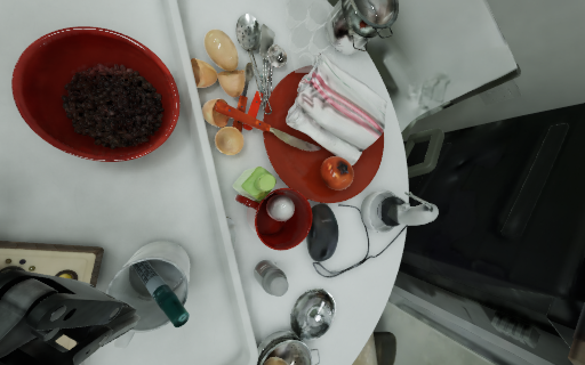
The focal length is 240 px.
Between the tea towel seen at (296, 119) and pixel (56, 119), the lens is nearest to pixel (56, 119).
In camera coordinates, the red bowl seen at (43, 72) has a depth of 28.6 cm.
The actual distance between pixel (365, 288) and the tea towel seen at (296, 119) is close to 37.1 cm.
Between the red bowl seen at (43, 72) and the red-handled knife seen at (237, 115), the distance is 22.8 cm.
Relative to the camera, the red-handled knife seen at (237, 115) sits at a depth of 37.2 cm.
The real-world distance between pixel (303, 209) and the white striped towel seen at (346, 113) is approximately 17.3 cm.
